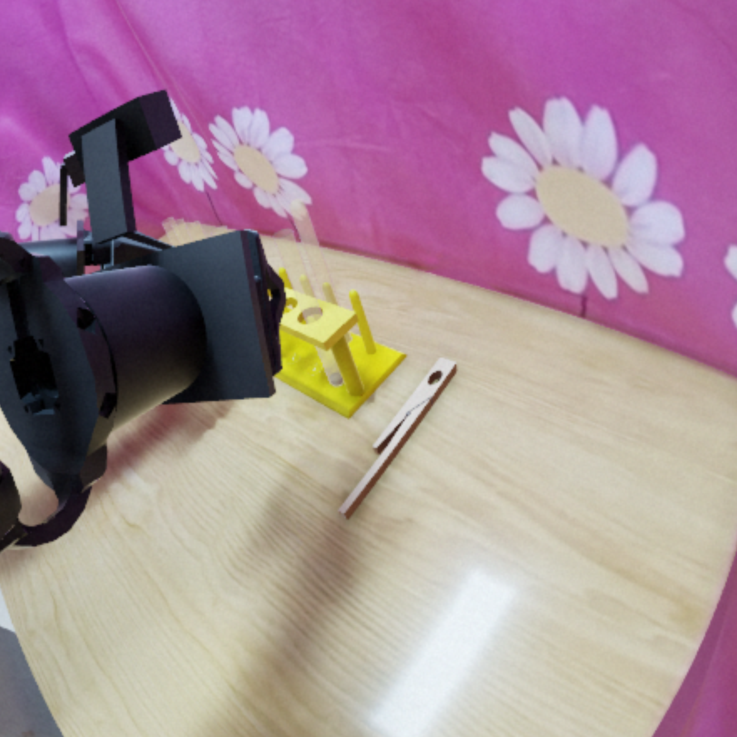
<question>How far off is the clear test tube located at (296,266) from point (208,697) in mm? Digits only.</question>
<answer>323</answer>
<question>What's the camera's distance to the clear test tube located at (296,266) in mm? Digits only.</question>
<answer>320</answer>
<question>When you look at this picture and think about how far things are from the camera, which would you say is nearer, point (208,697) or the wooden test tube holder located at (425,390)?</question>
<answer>point (208,697)</answer>
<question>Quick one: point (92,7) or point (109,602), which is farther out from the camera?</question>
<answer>point (92,7)</answer>
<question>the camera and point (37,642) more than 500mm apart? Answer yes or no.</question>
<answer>No</answer>
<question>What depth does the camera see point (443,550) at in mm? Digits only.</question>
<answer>285</answer>
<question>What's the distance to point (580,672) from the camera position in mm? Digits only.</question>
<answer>203</answer>
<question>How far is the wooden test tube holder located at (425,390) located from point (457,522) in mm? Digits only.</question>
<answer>120</answer>
